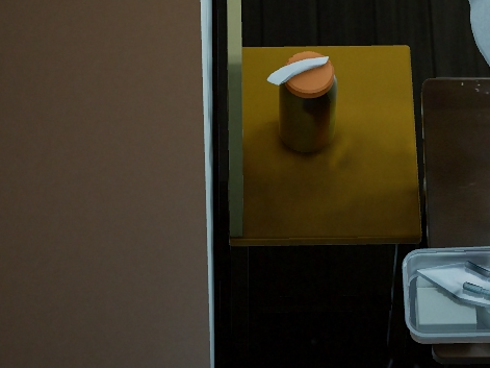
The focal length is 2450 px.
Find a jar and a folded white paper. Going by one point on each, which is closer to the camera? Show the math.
Jar: pixel (318, 107), depth: about 441.5 cm
Folded white paper: pixel (445, 280), depth: about 396.9 cm
Comparison: 396.9 < 441.5
Closer to the camera: folded white paper
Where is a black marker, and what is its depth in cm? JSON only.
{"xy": [468, 266], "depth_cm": 397.4}
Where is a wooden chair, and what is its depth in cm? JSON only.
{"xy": [374, 115], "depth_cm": 459.0}
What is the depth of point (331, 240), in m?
4.440
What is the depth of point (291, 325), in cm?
485.0
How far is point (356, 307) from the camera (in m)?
4.674
